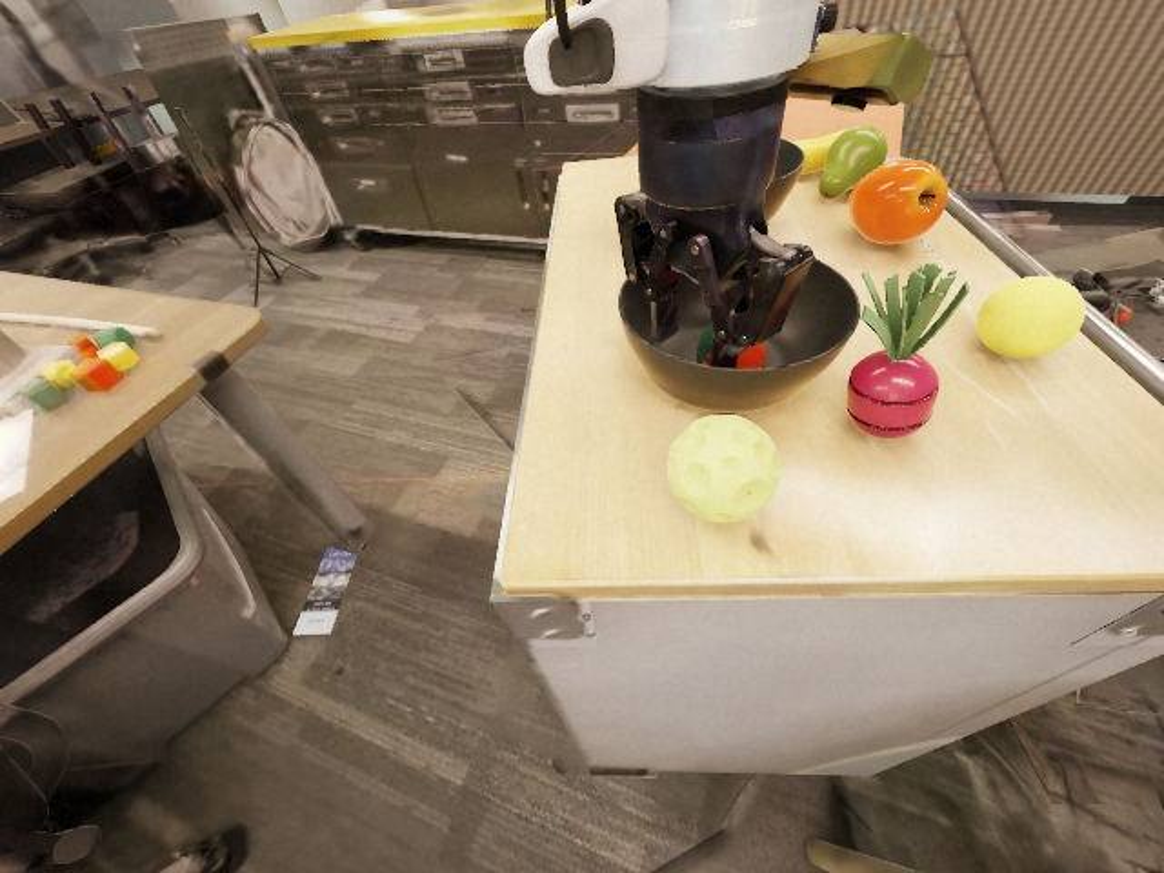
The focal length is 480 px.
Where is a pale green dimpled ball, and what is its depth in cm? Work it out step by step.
Position in the image: (708, 455)
Edges: (667, 469), (780, 469)
Apparent size = 780 - 667 = 113 px
True size: about 6.3 cm
Depth = focal length * true size / apparent size = 480 * 6.3 / 113 = 26.8 cm
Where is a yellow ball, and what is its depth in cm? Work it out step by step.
Position in the image: (1030, 324)
Edges: (1031, 276), (1031, 358)
Apparent size = 358 - 276 = 82 px
True size: about 5.9 cm
Depth = focal length * true size / apparent size = 480 * 5.9 / 82 = 34.5 cm
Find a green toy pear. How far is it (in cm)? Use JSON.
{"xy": [864, 153], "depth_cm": 55.3}
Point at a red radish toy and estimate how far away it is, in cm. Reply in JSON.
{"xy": [901, 419], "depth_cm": 30.5}
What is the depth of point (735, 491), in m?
0.26
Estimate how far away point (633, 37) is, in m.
0.20
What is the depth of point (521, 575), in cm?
29.3
